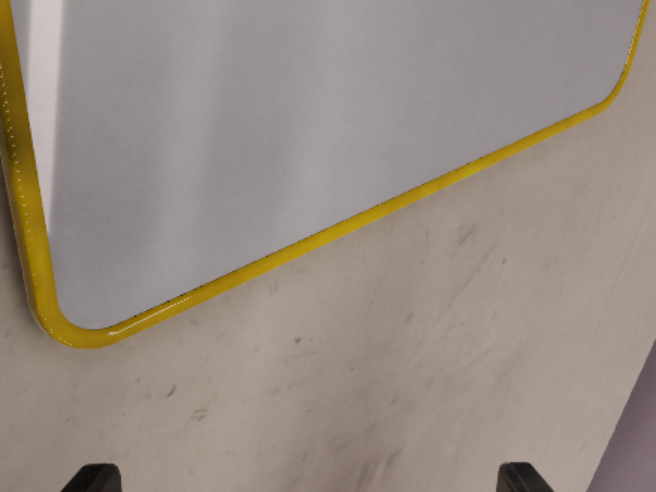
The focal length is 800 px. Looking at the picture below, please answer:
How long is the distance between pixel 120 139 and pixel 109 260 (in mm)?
33

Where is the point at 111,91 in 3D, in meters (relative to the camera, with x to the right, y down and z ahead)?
(-0.050, -0.035, 0.183)

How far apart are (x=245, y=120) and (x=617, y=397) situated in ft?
1.78

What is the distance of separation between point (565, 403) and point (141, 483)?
0.38 metres

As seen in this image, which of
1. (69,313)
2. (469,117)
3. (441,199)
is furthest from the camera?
(441,199)

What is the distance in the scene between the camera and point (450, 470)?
0.46m

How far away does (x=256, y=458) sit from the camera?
0.30m

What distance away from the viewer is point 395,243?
1.013 feet

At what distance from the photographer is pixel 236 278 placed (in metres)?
0.24

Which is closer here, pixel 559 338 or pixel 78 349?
pixel 78 349

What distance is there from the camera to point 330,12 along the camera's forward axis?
0.22 metres

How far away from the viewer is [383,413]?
0.36 metres

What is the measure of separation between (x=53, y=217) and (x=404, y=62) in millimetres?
123

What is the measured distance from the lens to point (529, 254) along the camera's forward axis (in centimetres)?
40.5

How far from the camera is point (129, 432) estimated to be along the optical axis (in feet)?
0.81

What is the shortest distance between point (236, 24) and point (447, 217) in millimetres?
154

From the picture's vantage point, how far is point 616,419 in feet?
2.27

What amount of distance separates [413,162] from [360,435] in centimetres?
13.9

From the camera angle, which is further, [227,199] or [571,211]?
[571,211]

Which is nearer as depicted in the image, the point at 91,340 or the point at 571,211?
the point at 91,340

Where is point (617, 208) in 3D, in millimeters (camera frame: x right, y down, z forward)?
(170, -22, 467)

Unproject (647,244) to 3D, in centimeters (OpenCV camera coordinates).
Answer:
(21.6, -0.1, 53.7)

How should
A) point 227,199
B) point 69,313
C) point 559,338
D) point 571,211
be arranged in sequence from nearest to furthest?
point 69,313 < point 227,199 < point 571,211 < point 559,338
